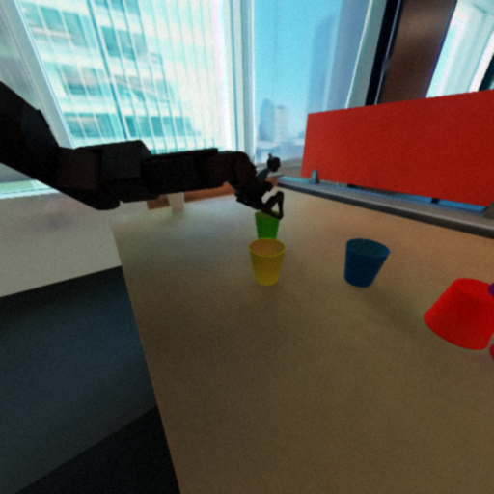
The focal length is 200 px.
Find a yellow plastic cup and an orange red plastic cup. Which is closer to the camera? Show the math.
Yellow plastic cup: pixel (264, 268), depth ≈ 39.8 cm
Orange red plastic cup: pixel (470, 306), depth ≈ 27.7 cm
Comparison: 27.7 < 39.8
Closer to the camera: orange red plastic cup
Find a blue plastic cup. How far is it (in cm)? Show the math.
Position in the image: (356, 272)
Edges: (363, 287), (369, 239)
Size in the image = sqrt((369 - 363)^2 + (287 - 239)^2) = 48 px
Real size ≈ 10.3 cm
Depth = focal length * real size / size in the image = 200 * 10.3 / 48 = 42.9 cm
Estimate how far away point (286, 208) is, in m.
0.884
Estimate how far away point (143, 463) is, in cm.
54.5
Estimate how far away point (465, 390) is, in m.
0.247
